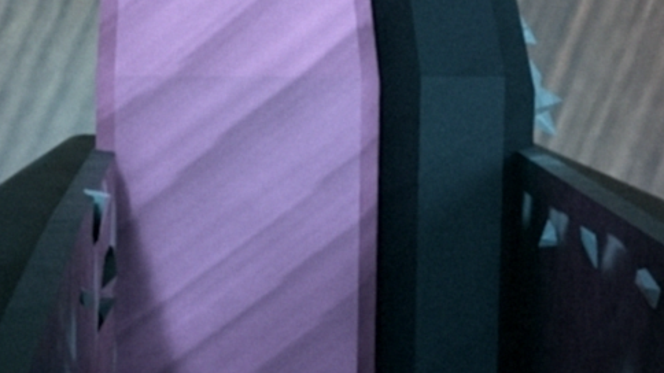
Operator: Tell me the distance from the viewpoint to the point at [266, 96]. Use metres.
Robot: About 0.065 m.
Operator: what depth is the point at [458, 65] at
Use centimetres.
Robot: Roughly 6.7 cm.
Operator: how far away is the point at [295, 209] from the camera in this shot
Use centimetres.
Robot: About 6.6 cm from the camera.
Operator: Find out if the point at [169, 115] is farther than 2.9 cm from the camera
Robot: Yes.
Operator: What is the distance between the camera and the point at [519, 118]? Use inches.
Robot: 2.7 in.
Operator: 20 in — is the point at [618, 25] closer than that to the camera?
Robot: Yes.
